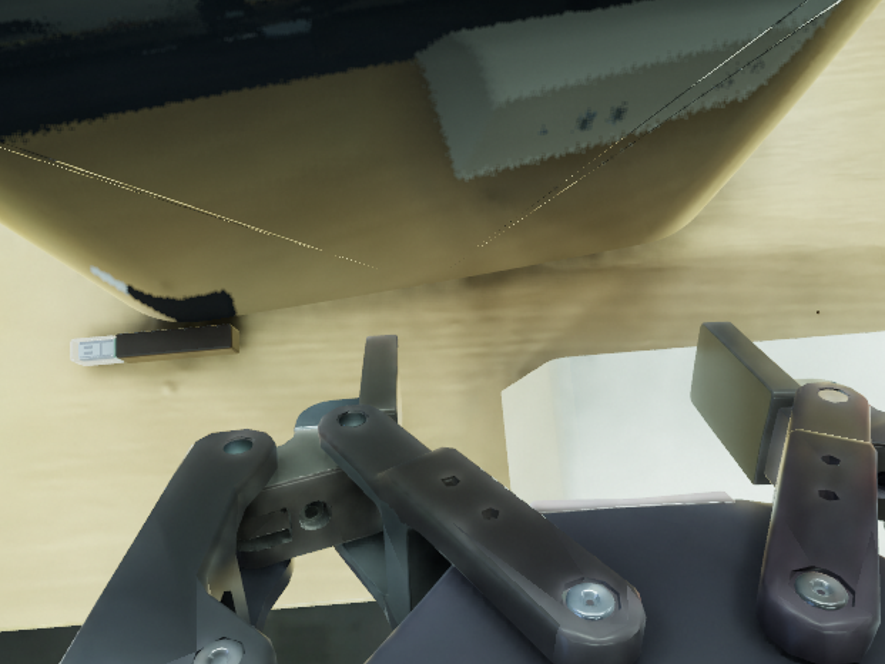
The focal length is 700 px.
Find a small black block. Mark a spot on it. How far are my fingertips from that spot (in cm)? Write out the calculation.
Where the fingertips would meet: pixel (543, 351), depth ≈ 17.4 cm
Small black block: pixel (124, 352), depth ≈ 26.2 cm
Forward = object depth − fingertip depth = 26.2 − 17.4 = 8.8 cm
Right of the fingertips ≈ -14.6 cm
Down from the fingertips ≈ -0.2 cm
Total distance = √(forward² + right² + down²) = √(8.8² + (-14.6)² + (-0.2)²) = 17.0 cm
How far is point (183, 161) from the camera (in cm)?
15.4
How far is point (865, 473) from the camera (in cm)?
9.6
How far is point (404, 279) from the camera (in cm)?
25.9
